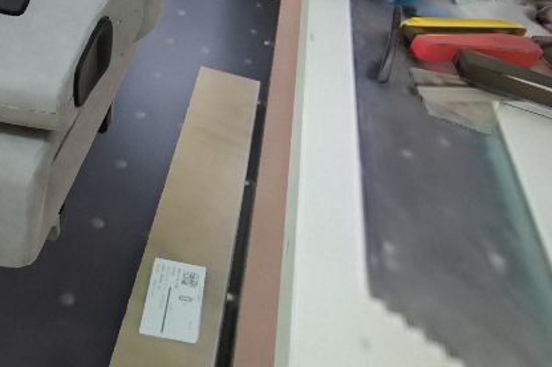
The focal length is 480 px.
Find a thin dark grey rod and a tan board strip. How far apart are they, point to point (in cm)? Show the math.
Thin dark grey rod: at (385, 65), depth ≈ 38.8 cm
Tan board strip: at (190, 245), depth ≈ 38.8 cm
Offset across the image ≈ 21.4 cm
Depth offset = 38.8 - 38.8 = 0.0 cm
Distance = sqrt(offset across the image^2 + depth offset^2) = sqrt(21.4^2 + 0.0^2) = 21.4 cm
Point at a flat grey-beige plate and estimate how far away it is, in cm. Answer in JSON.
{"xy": [478, 105], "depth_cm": 38.8}
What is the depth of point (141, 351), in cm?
32.6
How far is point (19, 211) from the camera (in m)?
0.175
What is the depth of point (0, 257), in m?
0.195
